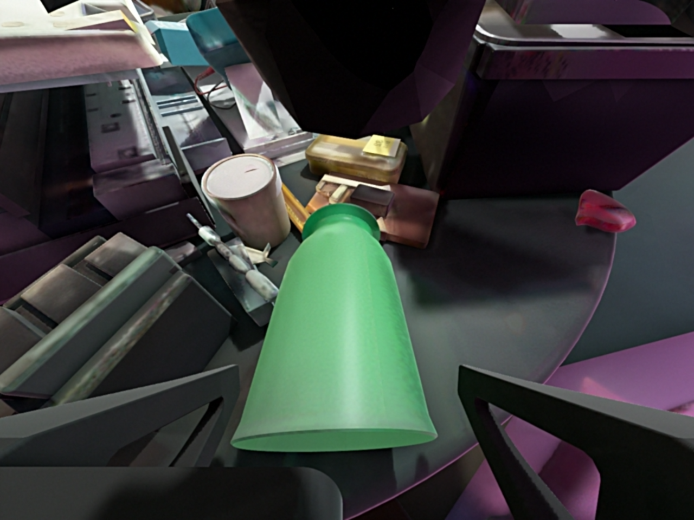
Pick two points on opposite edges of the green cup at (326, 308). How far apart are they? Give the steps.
Physical size ≈ 14.4 cm
Opposite edges: (321, 206), (334, 451)
Size in pixels = √((334 − 321)² + (451 − 206)²) = 245 px
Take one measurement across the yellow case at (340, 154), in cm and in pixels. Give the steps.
Physical size ≈ 11.0 cm
Opposite edges: (305, 151), (404, 161)
Size in pixels = √((404 − 305)² + (161 − 151)²) = 100 px
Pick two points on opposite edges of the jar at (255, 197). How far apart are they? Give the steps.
Physical size ≈ 4.9 cm
Opposite edges: (224, 219), (275, 184)
Size in pixels = √((275 − 224)² + (219 − 184)²) = 62 px
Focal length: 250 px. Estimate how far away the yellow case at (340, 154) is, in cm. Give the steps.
Depth = focal length × physical size ÷ size in pixels = 250 × 11.0 ÷ 100 = 27.5 cm
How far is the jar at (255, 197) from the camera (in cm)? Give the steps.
Depth = focal length × physical size ÷ size in pixels = 250 × 4.9 ÷ 62 = 19.8 cm
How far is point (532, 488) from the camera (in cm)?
7.6
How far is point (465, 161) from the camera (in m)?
0.211
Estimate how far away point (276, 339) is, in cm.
10.2
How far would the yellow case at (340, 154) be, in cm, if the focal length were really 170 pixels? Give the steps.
Depth = focal length × physical size ÷ size in pixels = 170 × 11.0 ÷ 100 = 18.7 cm
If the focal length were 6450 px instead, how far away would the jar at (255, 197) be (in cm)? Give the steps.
Depth = focal length × physical size ÷ size in pixels = 6450 × 4.9 ÷ 62 = 509.8 cm
